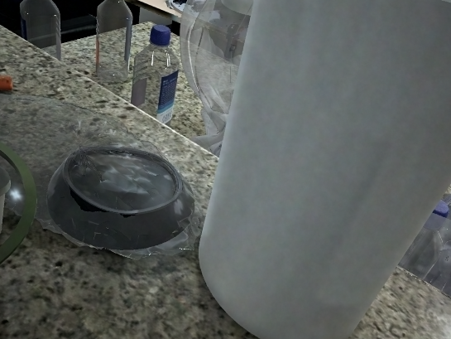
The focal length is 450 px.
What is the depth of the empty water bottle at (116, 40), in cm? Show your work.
Real size ~ 6.3 cm
Endpoints: (96, 40), (130, 41)
Apparent size = sqrt((130 - 96)**2 + (41 - 40)**2) = 34 px
Depth = focal length * real size / apparent size = 450 * 6.3 / 34 = 83.4 cm
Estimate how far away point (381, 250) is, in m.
0.302
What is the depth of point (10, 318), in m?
0.356
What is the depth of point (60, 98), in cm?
60.7
